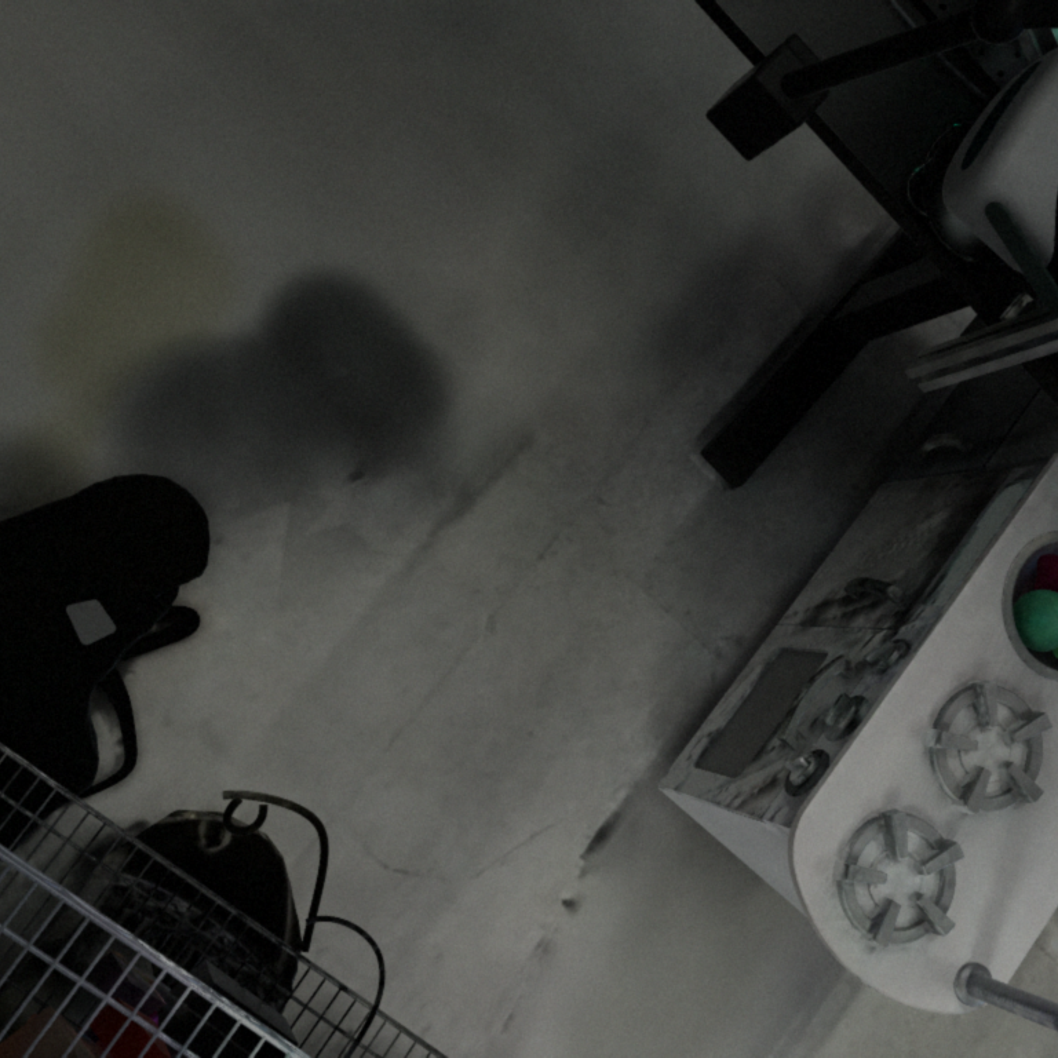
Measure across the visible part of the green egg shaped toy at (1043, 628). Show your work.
True size ≈ 6.6 cm
Endpoints: (1043, 589), (1043, 651)
Size in pixels = 651 - 589 = 62 px
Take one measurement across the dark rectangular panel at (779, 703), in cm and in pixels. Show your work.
True size ≈ 26.1 cm
Endpoints: (710, 804), (832, 628)
Size in pixels = √((832 - 710)² + (804 - 628)²) = 214 px
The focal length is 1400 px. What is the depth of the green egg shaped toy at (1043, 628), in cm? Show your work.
Distance from the camera = focal length · true size / size in pixels = 1400 · 6.6 / 62 = 149.0 cm
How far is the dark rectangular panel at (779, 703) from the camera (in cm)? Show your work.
Distance from the camera = focal length · true size / size in pixels = 1400 · 26.1 / 214 = 170.7 cm
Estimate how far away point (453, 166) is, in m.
1.82
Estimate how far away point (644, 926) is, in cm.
182.9
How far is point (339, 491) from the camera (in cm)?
175.3
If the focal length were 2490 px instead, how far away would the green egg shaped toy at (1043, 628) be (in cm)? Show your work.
Distance from the camera = focal length · true size / size in pixels = 2490 · 6.6 / 62 = 265.1 cm
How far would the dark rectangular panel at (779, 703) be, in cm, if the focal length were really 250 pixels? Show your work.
Distance from the camera = focal length · true size / size in pixels = 250 · 26.1 / 214 = 30.5 cm
